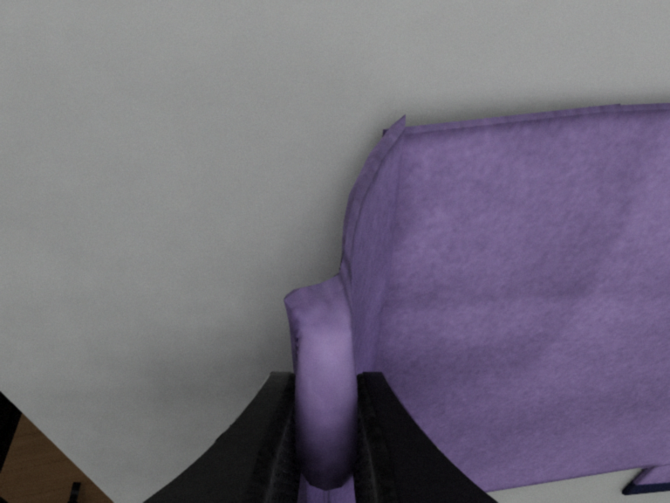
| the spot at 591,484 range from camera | 39 centimeters. |
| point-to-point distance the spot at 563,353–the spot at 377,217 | 16 centimeters. |
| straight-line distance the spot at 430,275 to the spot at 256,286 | 7 centimeters. |
